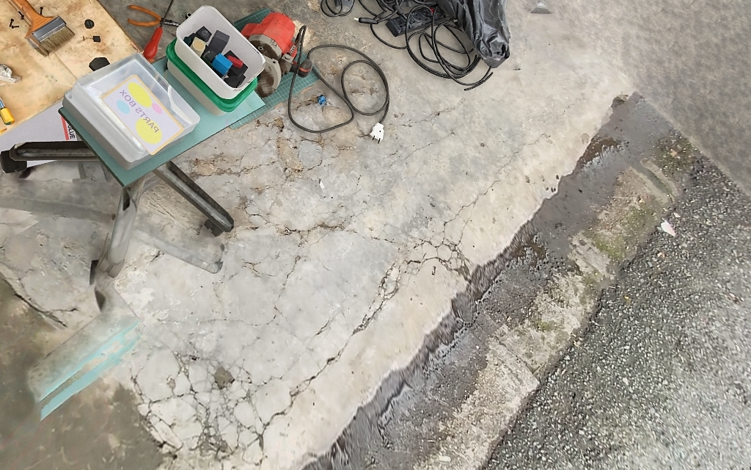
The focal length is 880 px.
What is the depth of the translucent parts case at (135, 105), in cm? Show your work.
Physical span ≈ 21.0 cm
Endpoints: (101, 68), (170, 142)
Span in pixels = sqrt((170 - 101)^2 + (142 - 68)^2) = 101 px
Distance from the camera = focal length * physical span / span in pixels = 880 * 21.0 / 101 = 183.0 cm
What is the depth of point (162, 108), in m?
1.866
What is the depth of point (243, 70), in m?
1.970
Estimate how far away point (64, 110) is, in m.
1.850
